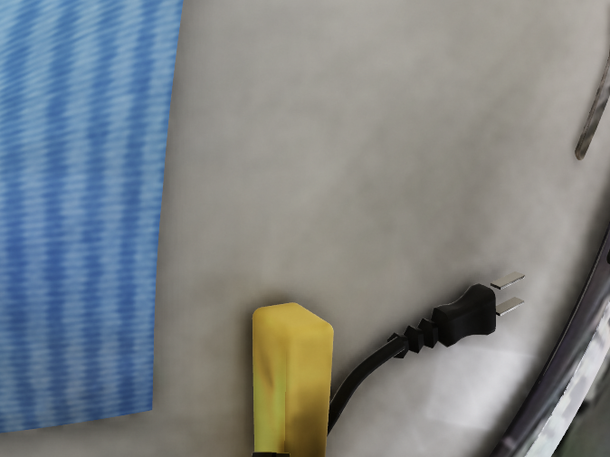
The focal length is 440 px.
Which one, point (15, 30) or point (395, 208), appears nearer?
point (15, 30)

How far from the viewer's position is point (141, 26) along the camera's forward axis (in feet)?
0.236

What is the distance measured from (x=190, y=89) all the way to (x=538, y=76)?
0.160 m

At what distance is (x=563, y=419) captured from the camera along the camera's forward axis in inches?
9.34

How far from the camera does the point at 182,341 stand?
0.117 m

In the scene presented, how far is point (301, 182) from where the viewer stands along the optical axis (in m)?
0.128

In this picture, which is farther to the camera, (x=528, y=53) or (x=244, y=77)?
(x=528, y=53)

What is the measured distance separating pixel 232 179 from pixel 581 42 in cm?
21.4

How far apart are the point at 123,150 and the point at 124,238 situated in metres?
0.016

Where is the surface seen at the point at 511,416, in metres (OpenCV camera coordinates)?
(0.119, 0.105, 0.214)

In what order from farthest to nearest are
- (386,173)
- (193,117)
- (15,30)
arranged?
(386,173)
(193,117)
(15,30)

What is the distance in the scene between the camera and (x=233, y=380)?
0.416 feet

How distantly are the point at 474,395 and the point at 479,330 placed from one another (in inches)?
1.96

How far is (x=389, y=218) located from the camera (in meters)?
0.146

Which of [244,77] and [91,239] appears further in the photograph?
[244,77]

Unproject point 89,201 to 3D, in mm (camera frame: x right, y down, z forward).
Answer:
(-38, -5, 71)

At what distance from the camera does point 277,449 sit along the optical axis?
0.114 metres

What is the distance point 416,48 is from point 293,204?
7.2cm

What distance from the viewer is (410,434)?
172 mm

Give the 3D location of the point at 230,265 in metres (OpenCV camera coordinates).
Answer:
(-0.021, 0.010, 0.121)

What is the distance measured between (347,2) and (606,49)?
203 millimetres

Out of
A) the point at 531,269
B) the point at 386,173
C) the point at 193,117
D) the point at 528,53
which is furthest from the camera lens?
the point at 531,269

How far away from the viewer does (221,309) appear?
0.122 metres
